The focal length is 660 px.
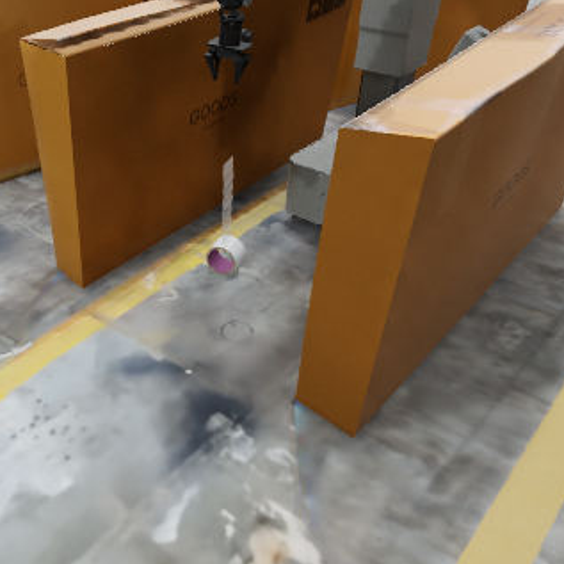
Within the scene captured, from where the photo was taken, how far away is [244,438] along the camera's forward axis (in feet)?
5.100

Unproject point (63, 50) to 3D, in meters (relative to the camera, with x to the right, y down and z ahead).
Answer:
(-0.532, -0.560, 1.523)

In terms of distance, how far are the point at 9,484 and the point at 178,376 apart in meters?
0.514

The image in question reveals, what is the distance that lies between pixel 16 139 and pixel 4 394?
1.262 metres

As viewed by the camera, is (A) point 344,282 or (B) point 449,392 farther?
(B) point 449,392

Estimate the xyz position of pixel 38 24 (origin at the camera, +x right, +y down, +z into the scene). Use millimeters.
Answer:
(-901, -955, 2306)

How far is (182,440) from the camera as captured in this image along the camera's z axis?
1.526m

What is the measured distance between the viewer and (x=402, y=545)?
1.383m

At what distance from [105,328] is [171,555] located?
2.419 ft

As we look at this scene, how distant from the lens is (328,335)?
1499 mm

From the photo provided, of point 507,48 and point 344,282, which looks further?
point 507,48

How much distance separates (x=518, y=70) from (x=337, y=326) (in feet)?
2.013

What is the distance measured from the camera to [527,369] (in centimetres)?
185.8

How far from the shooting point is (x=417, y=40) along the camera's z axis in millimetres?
2065

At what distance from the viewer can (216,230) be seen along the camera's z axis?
230.1cm

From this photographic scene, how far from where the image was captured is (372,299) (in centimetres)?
138.2
